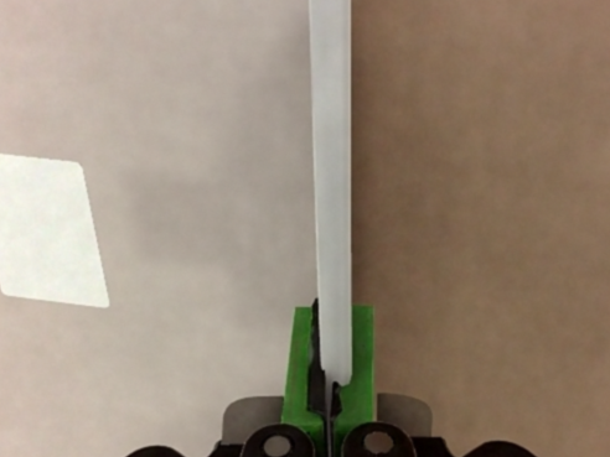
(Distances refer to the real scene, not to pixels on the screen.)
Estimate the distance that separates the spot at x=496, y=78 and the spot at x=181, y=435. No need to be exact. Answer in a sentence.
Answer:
The vector from the spot at x=496, y=78 to the spot at x=181, y=435 has a length of 0.16 meters.
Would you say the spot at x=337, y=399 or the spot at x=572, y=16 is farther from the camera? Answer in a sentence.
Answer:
Ranking the spot at x=337, y=399 and the spot at x=572, y=16 by depth, the farther comes out as the spot at x=572, y=16.
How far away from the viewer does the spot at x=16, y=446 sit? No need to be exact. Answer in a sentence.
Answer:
Measured from the camera, the spot at x=16, y=446 is 0.27 meters away.
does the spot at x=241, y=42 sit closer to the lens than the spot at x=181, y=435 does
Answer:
Yes
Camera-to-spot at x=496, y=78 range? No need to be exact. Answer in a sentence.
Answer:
The estimated depth of the spot at x=496, y=78 from the camera is 0.20 meters.
